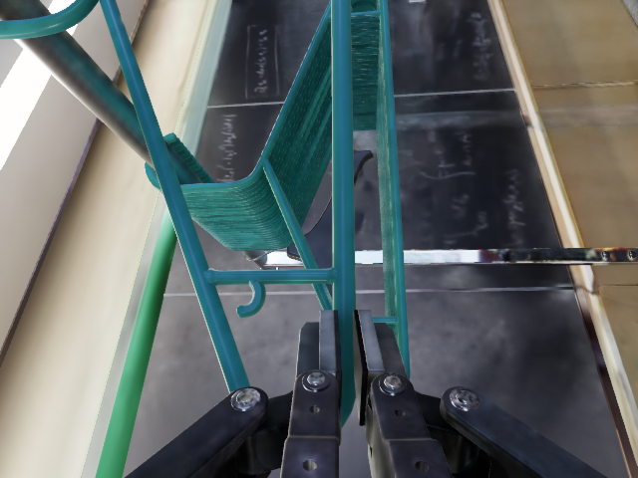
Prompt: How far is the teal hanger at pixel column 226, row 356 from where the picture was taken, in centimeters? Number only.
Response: 17.1

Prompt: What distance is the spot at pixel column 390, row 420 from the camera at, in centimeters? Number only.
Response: 11.6

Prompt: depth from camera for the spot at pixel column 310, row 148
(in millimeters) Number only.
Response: 555

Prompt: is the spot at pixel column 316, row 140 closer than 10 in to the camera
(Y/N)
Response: N

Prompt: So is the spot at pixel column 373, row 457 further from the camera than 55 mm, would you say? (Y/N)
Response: Y

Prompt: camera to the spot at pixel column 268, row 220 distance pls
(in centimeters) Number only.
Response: 51.8

